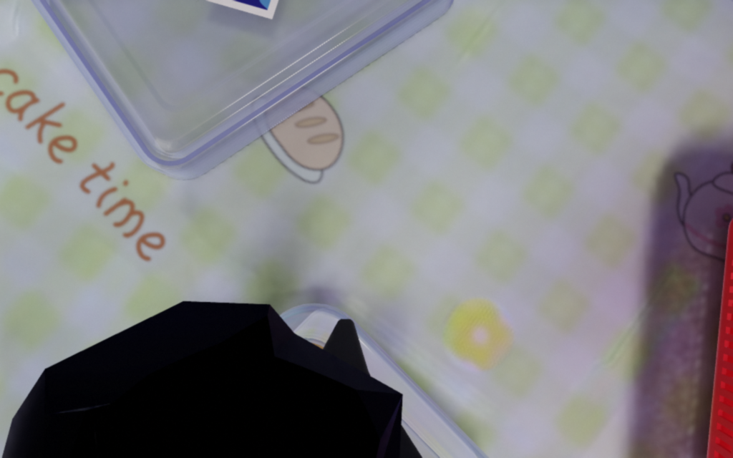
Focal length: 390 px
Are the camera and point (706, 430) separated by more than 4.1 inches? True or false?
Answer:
true
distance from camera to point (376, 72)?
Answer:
8.9 inches
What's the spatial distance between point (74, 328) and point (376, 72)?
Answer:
8.8 inches
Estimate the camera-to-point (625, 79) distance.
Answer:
9.1 inches
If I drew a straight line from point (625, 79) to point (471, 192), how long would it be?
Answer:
4.6 inches
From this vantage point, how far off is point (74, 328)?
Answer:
8.4 inches
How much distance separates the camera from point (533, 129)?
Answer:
9.0 inches
